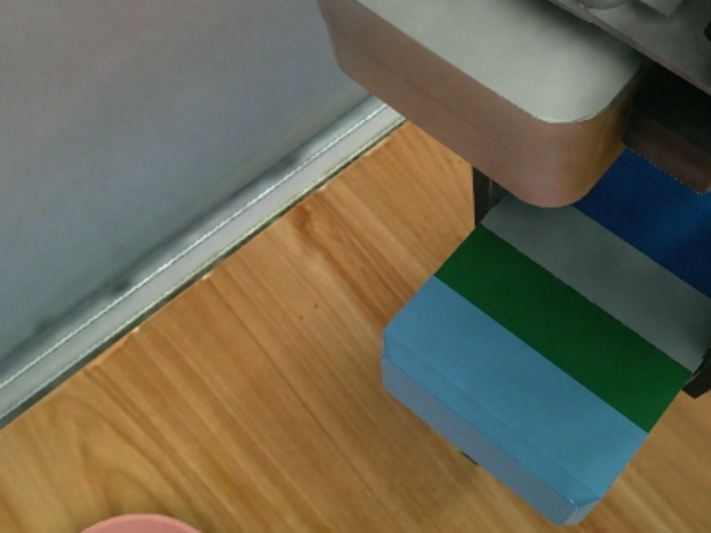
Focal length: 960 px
Is the spot at 550,518 more in the foreground than the spot at 281,371?
=> Yep
Is the spot at 434,29 more in the foreground than the spot at 302,182?
=> Yep
Is the spot at 504,259 more in the foreground than the spot at 238,456?
=> Yep
Give me the direct distance from the spot at 504,259 to the spot at 624,9. Give it in inches. Just the number.
=> 5.8
